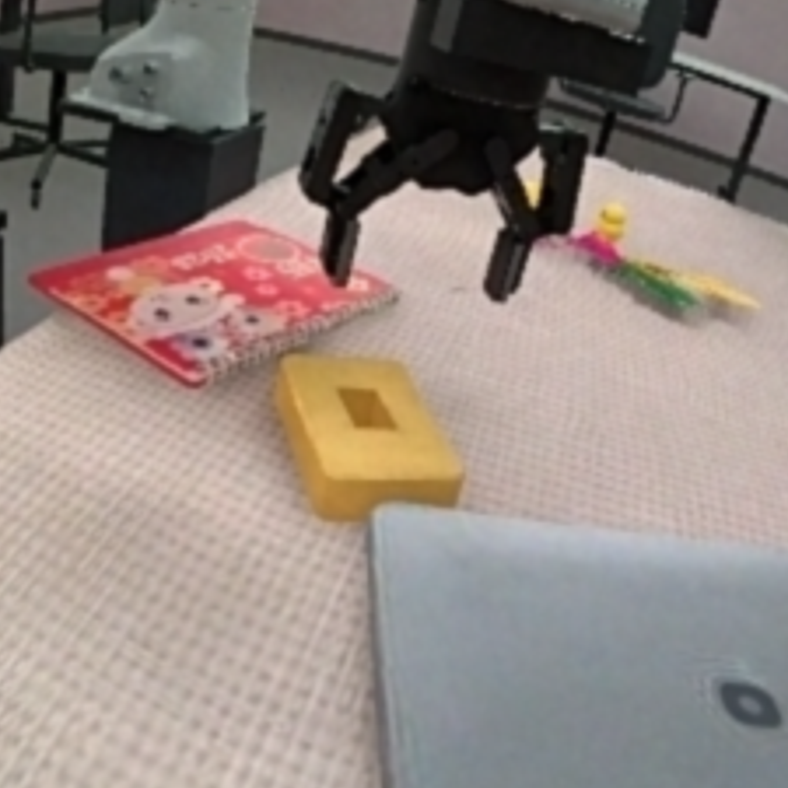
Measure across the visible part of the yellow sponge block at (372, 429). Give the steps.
Physical size ≈ 7.5 cm
Endpoints: (291, 443), (433, 420)
Size in pixels = √((433 − 291)² + (443 − 420)²) = 144 px
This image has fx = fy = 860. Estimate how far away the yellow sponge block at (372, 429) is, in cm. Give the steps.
Distance from the camera = focal length × physical size / size in pixels = 860 × 7.5 / 144 = 44.8 cm
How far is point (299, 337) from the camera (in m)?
0.530
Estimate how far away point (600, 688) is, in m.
0.334
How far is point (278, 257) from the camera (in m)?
0.629
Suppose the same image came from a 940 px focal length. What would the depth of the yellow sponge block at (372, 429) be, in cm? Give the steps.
Distance from the camera = focal length × physical size / size in pixels = 940 × 7.5 / 144 = 49.0 cm
